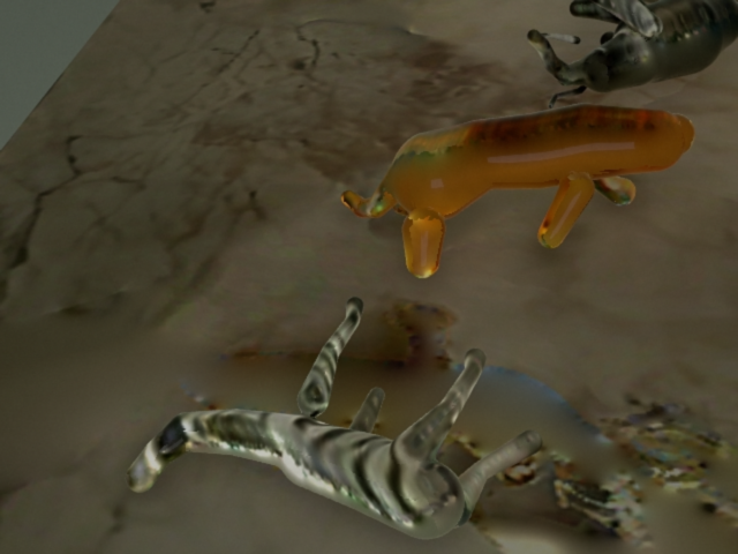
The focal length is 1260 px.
### Point x=182, y=429 is how far from the camera?
A. 0.42 m B. 0.24 m
A.

### Can you tell how far the orange striped toy tiger at x=447, y=172 is from the camera?
A. 1.06 m B. 2.28 m C. 0.49 m
C.

### Between point x=642, y=134 and the dark grey toy animal at x=653, y=54, which is nearer the lens?
A. point x=642, y=134 B. the dark grey toy animal at x=653, y=54
A.

### So how far is the dark grey toy animal at x=653, y=54 from the orange striped toy tiger at x=447, y=172?
A. 0.10 m B. 0.06 m C. 0.16 m
C.

